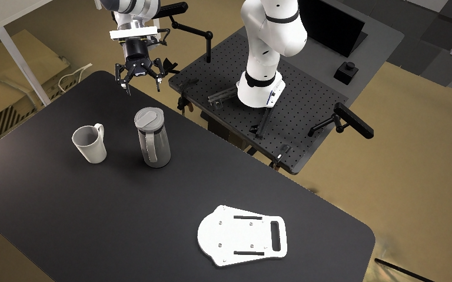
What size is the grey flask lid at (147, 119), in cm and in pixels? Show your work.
Physical span ≈ 8.8 cm
Edge pixels: (134, 119), (164, 119)
Span in pixels = 164 - 134 = 30 px
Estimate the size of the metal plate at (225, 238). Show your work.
Physical span ≈ 28.3 cm
Edge pixels: (197, 239), (284, 226)
Span in pixels = √((284 - 197)² + (239 - 226)²) = 88 px
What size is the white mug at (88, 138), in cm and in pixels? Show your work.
Physical span ≈ 13.5 cm
Edge pixels: (87, 125), (91, 162)
Span in pixels = √((91 - 87)² + (162 - 125)²) = 37 px
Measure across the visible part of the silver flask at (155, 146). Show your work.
Physical span ≈ 9.0 cm
Edge pixels: (141, 150), (168, 144)
Span in pixels = √((168 - 141)² + (150 - 144)²) = 28 px
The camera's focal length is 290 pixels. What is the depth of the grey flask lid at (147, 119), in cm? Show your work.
Distance = focal length · physical span / span in pixels = 290 · 8.8 / 30 = 85.1 cm
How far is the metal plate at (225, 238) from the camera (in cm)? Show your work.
Distance = focal length · physical span / span in pixels = 290 · 28.3 / 88 = 93.3 cm
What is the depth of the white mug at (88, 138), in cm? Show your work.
Distance = focal length · physical span / span in pixels = 290 · 13.5 / 37 = 105.8 cm
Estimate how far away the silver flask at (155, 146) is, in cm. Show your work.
Distance = focal length · physical span / span in pixels = 290 · 9.0 / 28 = 93.2 cm
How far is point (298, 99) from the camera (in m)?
1.293
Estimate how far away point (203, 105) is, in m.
1.224
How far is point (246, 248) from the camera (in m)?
0.899
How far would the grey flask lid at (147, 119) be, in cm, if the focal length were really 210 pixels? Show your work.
Distance = focal length · physical span / span in pixels = 210 · 8.8 / 30 = 61.6 cm
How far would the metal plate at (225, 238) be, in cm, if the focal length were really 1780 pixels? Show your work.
Distance = focal length · physical span / span in pixels = 1780 · 28.3 / 88 = 572.4 cm
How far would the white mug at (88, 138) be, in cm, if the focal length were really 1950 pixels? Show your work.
Distance = focal length · physical span / span in pixels = 1950 · 13.5 / 37 = 711.5 cm
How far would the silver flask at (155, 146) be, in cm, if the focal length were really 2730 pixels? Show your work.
Distance = focal length · physical span / span in pixels = 2730 · 9.0 / 28 = 877.5 cm
